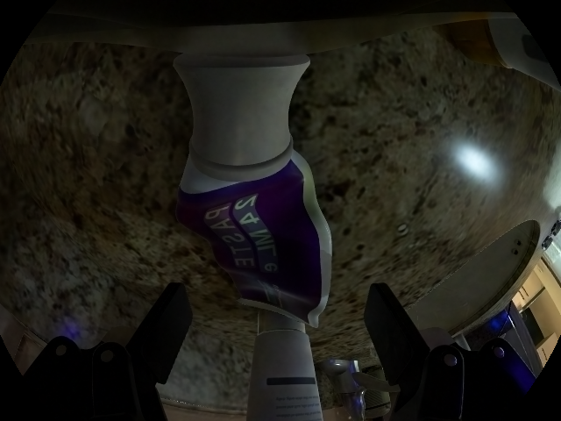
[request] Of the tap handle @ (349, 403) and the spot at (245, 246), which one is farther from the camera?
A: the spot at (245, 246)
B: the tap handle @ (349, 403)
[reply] B
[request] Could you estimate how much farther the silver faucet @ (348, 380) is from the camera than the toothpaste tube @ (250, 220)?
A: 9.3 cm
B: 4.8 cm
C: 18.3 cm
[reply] C
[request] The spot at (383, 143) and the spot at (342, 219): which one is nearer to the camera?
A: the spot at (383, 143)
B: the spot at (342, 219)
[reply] A
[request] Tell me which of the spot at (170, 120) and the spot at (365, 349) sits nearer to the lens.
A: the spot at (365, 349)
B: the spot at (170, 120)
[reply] B
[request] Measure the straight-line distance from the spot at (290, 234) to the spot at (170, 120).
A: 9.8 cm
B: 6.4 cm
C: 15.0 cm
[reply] B
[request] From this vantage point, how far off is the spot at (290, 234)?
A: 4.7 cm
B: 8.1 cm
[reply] B
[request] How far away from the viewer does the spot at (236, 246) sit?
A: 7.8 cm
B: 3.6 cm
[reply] A
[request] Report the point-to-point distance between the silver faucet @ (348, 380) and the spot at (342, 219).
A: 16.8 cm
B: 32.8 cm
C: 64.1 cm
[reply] B
